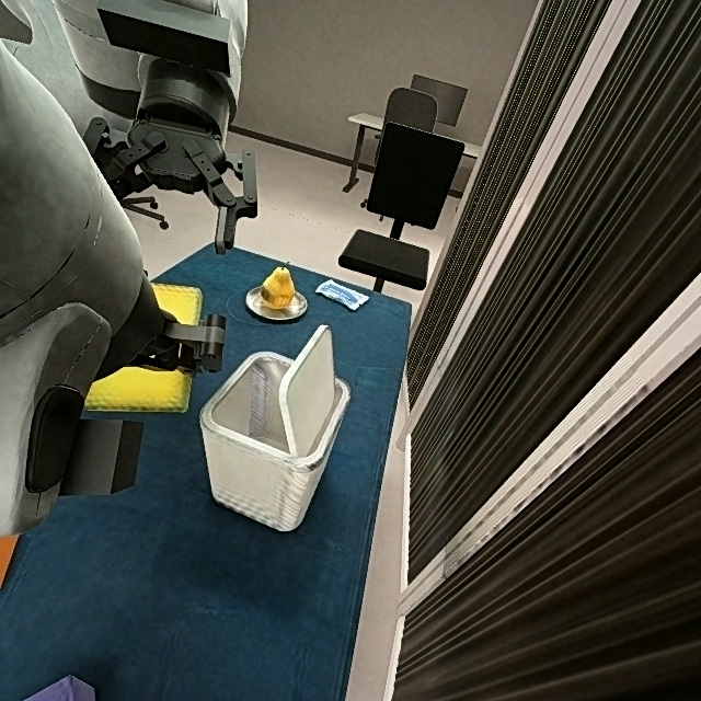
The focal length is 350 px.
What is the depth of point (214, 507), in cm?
45.5
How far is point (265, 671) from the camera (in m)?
0.35
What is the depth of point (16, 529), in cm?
9.5
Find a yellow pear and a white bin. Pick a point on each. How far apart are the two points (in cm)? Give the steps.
Yellow pear: at (283, 294), depth ≈ 76.6 cm
White bin: at (277, 421), depth ≈ 52.7 cm
Gap across the image ≈ 23.4 cm
Depth gap = 76.6 − 52.7 = 23.9 cm
Straight-line distance = √(gap across the image² + depth gap²) = √(23.4² + 23.9²) = 33.4 cm
